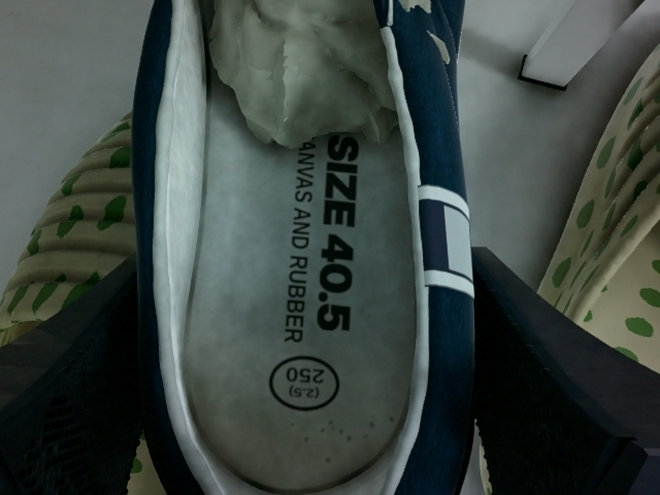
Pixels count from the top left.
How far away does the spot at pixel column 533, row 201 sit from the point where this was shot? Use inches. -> about 9.5 in
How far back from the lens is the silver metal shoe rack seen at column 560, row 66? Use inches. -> about 9.0 in
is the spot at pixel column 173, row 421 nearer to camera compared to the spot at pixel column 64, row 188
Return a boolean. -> true
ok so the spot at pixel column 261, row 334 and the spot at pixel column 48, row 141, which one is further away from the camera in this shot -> the spot at pixel column 48, row 141
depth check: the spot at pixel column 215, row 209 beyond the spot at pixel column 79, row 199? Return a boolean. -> false
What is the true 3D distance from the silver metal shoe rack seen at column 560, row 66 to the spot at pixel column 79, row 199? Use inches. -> about 7.9 in
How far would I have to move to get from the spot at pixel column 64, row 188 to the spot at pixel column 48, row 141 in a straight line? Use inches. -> about 2.9 in
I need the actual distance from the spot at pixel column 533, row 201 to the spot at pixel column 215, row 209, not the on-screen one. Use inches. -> about 6.4 in
